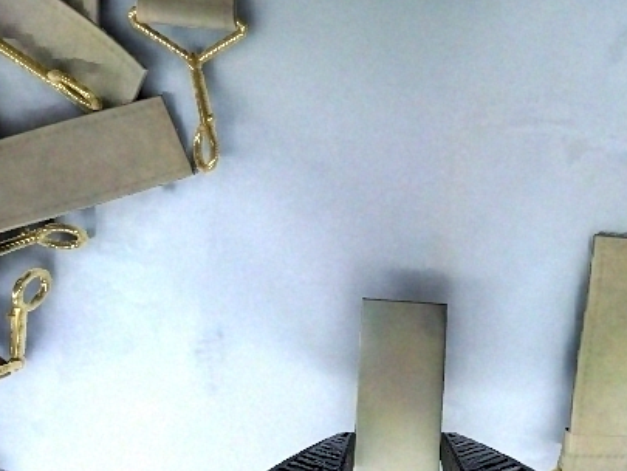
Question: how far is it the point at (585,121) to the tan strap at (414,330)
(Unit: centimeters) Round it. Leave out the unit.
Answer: 11

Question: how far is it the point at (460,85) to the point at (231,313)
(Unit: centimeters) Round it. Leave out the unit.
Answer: 14

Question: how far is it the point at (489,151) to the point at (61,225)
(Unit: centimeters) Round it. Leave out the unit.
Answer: 18

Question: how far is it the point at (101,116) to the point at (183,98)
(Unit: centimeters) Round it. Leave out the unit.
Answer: 3

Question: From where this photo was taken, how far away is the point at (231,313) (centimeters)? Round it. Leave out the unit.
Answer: 19

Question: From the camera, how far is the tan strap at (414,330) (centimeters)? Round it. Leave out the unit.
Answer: 15

